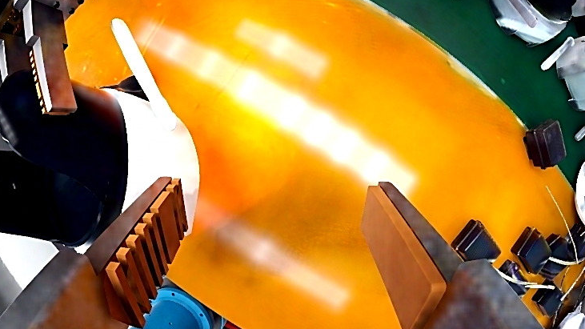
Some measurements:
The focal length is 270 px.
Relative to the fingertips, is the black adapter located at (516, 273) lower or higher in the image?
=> lower
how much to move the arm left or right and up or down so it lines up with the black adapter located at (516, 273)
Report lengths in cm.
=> right 29.8, down 16.2
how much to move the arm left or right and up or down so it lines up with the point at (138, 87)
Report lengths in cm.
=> left 17.1, up 2.2
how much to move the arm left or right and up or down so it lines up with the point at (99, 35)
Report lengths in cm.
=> left 26.6, up 11.0
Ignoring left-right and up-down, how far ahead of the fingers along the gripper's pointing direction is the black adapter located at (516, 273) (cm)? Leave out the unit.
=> 9.5
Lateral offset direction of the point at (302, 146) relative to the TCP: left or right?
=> right
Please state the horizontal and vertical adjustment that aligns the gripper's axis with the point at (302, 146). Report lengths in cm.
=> right 2.7, down 4.7
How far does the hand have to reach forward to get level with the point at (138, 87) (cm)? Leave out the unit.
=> 24.5
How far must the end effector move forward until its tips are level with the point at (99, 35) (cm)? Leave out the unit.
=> 30.0
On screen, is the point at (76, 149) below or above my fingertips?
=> above
